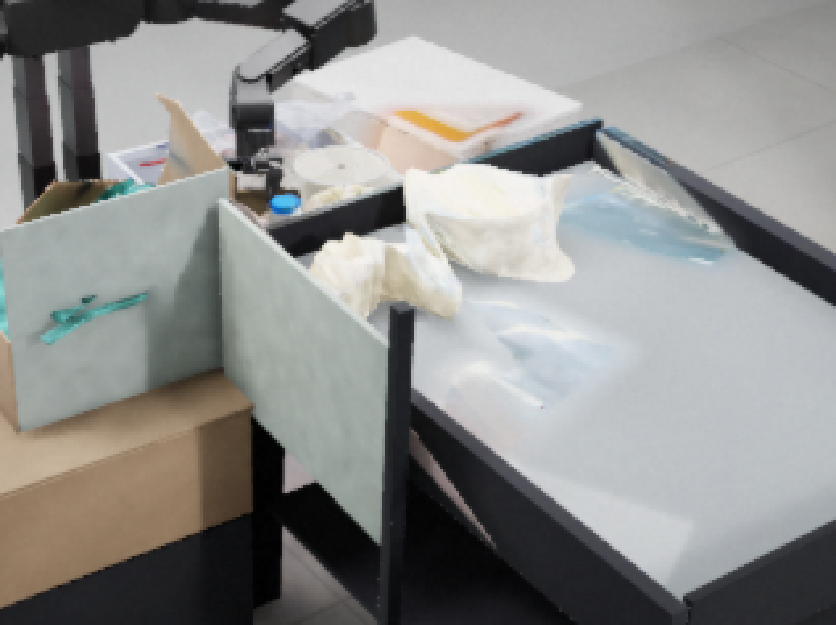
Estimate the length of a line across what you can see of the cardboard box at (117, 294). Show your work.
Actual span ≈ 39.3 cm
Edge pixels: (42, 193), (180, 379)
Span in the image = √((180 - 42)² + (379 - 193)²) = 232 px
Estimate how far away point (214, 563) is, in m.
2.88
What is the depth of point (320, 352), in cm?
249.0
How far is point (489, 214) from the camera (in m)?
2.88
